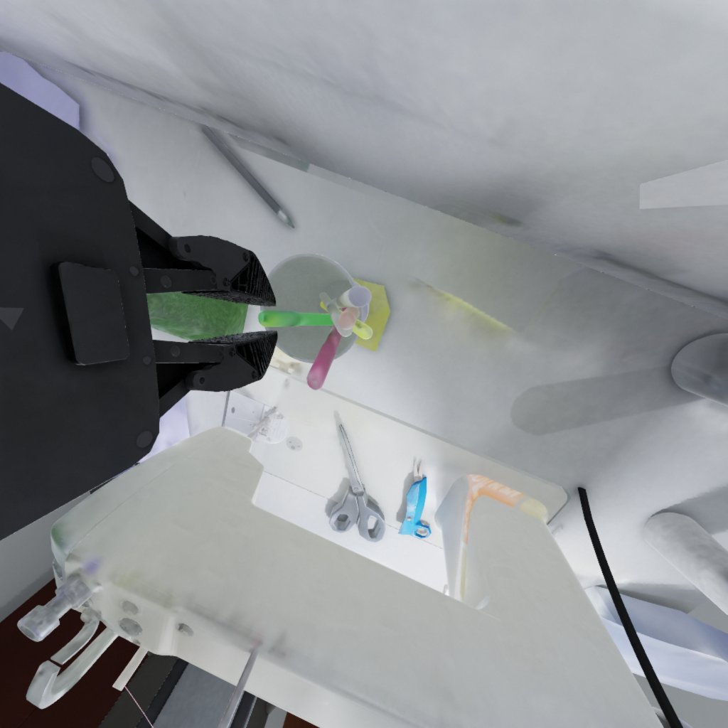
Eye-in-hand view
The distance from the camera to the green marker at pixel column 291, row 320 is 211 millimeters.
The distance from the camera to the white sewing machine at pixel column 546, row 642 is 188 millimeters.
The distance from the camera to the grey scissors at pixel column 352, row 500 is 360 millimeters.
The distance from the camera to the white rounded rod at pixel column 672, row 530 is 284 millimeters.
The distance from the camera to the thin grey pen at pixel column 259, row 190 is 262 millimeters.
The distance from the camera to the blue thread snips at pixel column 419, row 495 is 341 millimeters.
